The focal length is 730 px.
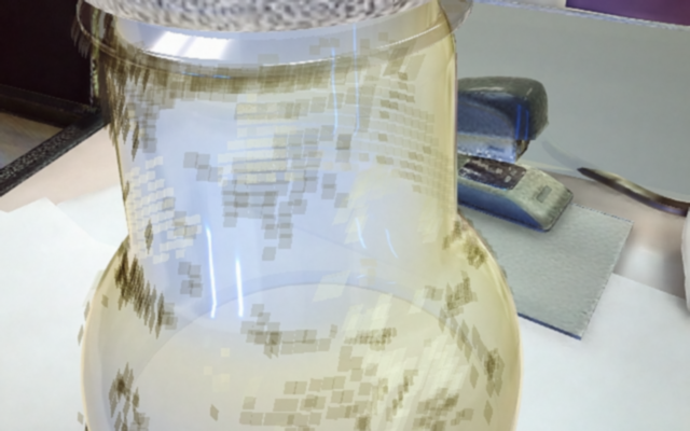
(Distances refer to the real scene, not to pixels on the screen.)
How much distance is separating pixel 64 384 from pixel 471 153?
0.20 meters

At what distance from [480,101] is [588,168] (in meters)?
0.08

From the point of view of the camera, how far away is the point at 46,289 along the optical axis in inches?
11.89

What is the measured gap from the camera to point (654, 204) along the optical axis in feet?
1.12

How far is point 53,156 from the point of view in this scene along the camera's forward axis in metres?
0.39

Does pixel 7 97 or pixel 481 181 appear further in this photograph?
pixel 7 97

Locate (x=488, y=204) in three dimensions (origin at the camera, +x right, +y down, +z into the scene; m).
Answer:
(0.065, -0.005, 0.332)

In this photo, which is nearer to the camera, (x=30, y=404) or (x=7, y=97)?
(x=30, y=404)

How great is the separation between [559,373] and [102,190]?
23.1cm

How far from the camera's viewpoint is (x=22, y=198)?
361 mm

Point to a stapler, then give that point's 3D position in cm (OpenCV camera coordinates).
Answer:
(486,160), at (6.8, -2.6, 34.9)

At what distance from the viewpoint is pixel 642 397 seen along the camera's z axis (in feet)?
0.82

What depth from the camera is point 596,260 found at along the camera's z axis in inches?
12.09

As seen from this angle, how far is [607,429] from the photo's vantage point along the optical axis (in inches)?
9.44

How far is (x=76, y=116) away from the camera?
0.45 m

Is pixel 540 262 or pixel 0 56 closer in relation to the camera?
pixel 540 262

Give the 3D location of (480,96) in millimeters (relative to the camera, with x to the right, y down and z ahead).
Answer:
(58, -51, 315)

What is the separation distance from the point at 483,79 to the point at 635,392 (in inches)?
5.73
